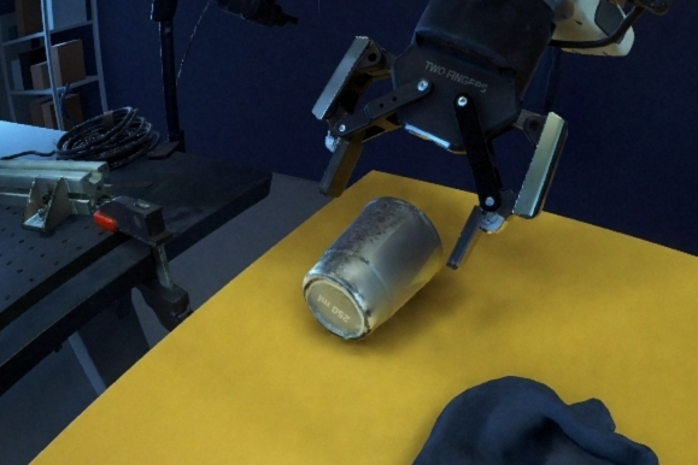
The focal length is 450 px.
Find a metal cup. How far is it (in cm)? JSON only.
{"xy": [373, 292], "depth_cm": 24.0}
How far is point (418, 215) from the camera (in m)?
0.271
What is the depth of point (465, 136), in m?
0.236
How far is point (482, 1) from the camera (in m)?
0.205
